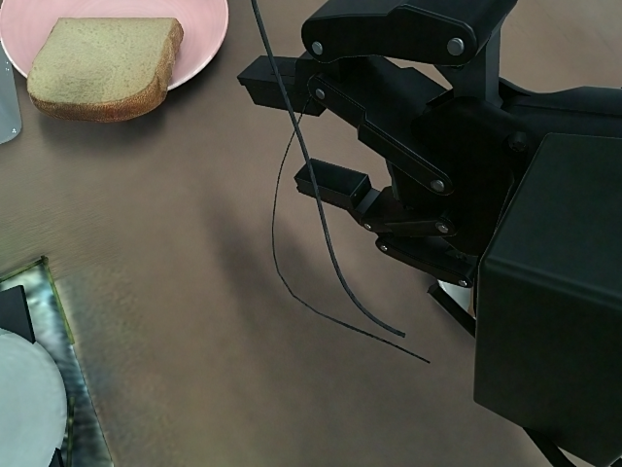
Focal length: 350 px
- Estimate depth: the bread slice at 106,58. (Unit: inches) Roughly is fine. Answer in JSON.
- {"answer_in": 12}
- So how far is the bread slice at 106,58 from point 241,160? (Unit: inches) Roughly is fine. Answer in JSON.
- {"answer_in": 5}
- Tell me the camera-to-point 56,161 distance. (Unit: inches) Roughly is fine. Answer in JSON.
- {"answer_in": 12}
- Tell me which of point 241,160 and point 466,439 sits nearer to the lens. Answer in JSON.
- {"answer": "point 466,439"}
